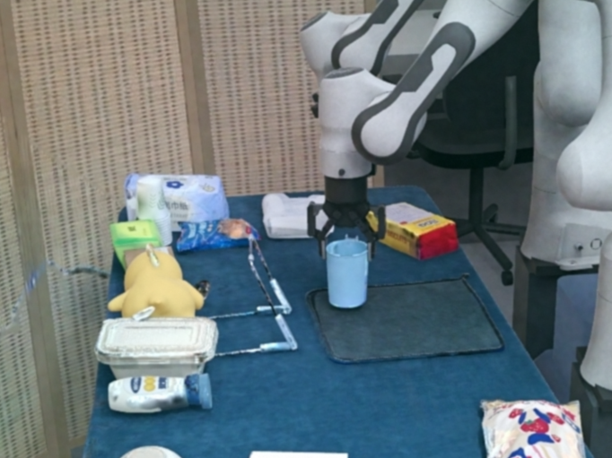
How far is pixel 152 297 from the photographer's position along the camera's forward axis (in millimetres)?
1826

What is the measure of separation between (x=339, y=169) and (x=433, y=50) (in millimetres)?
279

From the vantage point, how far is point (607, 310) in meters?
1.629

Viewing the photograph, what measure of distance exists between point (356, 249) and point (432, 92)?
0.389m

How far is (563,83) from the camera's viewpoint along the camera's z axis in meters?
1.929

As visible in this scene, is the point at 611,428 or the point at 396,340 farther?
the point at 396,340

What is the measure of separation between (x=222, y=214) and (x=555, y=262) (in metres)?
0.708

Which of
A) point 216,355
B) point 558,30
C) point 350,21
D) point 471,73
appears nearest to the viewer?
point 216,355

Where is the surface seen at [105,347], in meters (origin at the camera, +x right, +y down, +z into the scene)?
(-0.315, 0.186, 1.716)

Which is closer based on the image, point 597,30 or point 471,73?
point 597,30

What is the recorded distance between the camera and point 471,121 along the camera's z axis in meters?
3.730

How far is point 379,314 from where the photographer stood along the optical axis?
194.2 centimetres

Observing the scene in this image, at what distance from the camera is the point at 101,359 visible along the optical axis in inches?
67.00

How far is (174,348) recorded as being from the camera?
170.5 centimetres

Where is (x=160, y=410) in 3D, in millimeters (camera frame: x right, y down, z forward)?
(-220, 274, 1647)

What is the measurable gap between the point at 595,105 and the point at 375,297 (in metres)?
0.521

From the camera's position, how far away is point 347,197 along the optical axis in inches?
73.35
